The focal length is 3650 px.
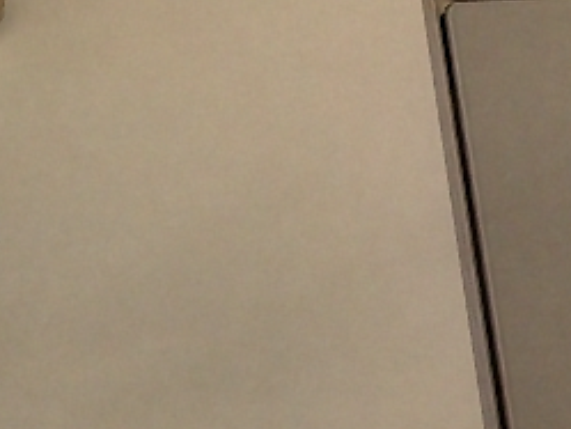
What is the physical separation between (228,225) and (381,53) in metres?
0.202

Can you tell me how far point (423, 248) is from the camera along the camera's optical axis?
256.0 cm

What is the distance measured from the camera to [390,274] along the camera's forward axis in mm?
2544

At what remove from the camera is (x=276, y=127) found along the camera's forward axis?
2.633 metres

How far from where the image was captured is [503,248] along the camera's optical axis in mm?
2559

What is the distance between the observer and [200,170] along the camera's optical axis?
8.545 feet

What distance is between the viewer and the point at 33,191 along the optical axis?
2.589 m

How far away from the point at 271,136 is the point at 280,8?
0.129m

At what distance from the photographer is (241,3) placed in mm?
2715

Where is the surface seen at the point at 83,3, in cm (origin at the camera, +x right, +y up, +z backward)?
(-15.0, 15.7, -271.3)

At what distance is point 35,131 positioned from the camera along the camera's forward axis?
8.619ft

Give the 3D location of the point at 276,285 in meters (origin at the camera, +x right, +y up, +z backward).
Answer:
(-0.006, -0.049, -2.536)

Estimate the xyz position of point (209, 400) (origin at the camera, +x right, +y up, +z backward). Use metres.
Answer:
(-0.051, -0.125, -2.469)

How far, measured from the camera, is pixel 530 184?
8.527 feet

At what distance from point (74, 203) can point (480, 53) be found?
1.076ft

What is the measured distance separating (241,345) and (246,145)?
0.604ft

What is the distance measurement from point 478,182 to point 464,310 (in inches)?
4.65
